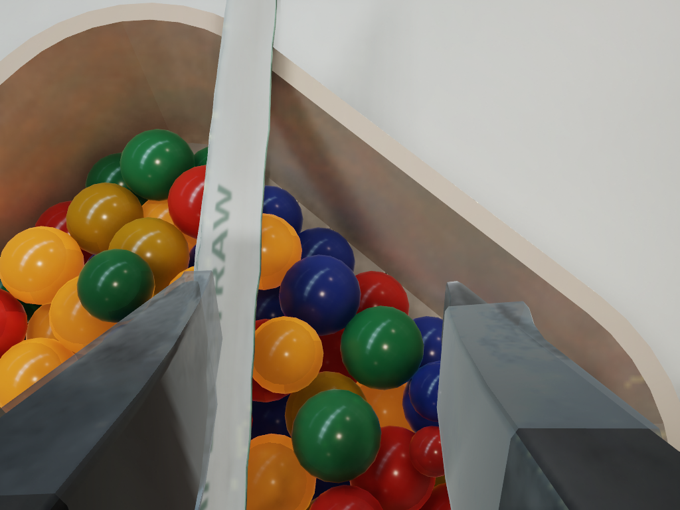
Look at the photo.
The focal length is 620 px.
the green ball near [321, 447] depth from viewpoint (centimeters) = 11.6
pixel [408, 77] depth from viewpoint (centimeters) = 19.2
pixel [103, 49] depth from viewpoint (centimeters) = 14.5
